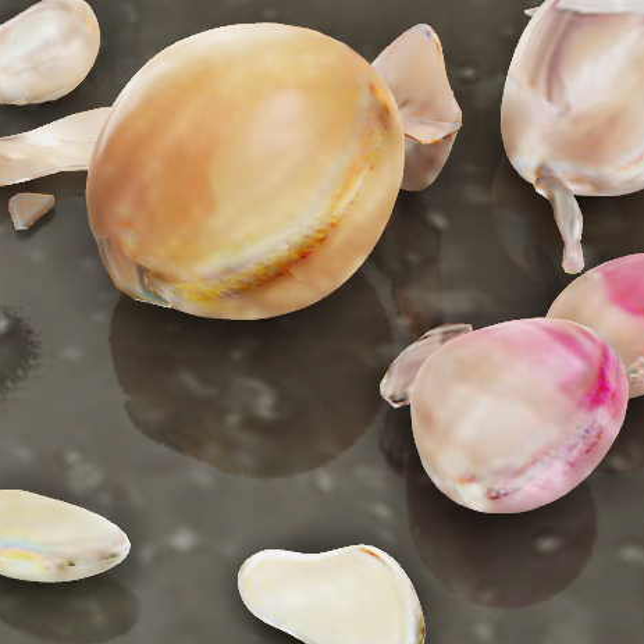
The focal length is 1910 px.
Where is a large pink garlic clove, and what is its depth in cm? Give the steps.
Pixel: (540, 390)
Endpoints: (420, 458), (611, 345)
Span in the image = sqrt((611 - 420)^2 + (458 - 345)^2) = 222 px
True span: about 3.8 cm
Depth = focal length * true span / span in the image = 1910 * 3.8 / 222 = 32.7 cm
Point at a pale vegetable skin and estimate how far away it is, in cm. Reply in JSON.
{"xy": [20, 162], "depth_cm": 38.5}
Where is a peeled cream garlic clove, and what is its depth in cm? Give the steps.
Pixel: (363, 607)
Endpoints: (260, 552), (424, 640)
Span in the image = sqrt((424 - 260)^2 + (640 - 552)^2) = 186 px
True span: about 3.3 cm
Depth = focal length * true span / span in the image = 1910 * 3.3 / 186 = 33.9 cm
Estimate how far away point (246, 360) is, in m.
0.361
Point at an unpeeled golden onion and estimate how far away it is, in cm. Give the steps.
Pixel: (266, 141)
Endpoints: (159, 305), (337, 40)
Span in the image = sqrt((337 - 159)^2 + (305 - 40)^2) = 319 px
True span: about 5.7 cm
Depth = focal length * true span / span in the image = 1910 * 5.7 / 319 = 34.1 cm
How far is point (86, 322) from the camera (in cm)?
36.8
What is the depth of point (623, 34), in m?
0.355
